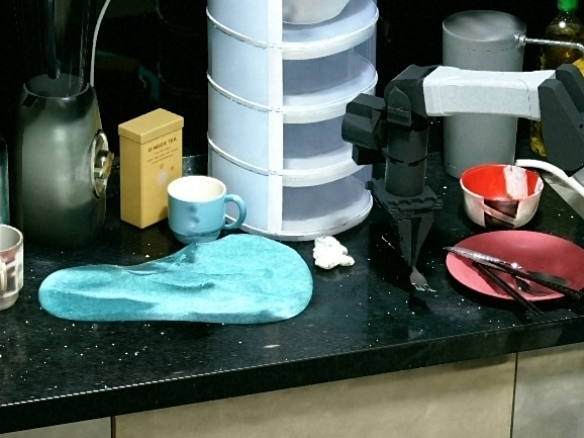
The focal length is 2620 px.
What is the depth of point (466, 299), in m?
3.793
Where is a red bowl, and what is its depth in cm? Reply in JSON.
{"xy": [497, 210], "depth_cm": 393.4}
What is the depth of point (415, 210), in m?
3.732
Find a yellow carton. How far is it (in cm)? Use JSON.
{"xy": [147, 150], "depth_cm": 389.9}
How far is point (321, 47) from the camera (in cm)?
380.3
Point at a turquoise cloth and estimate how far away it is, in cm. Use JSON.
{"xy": [244, 278], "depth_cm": 379.7}
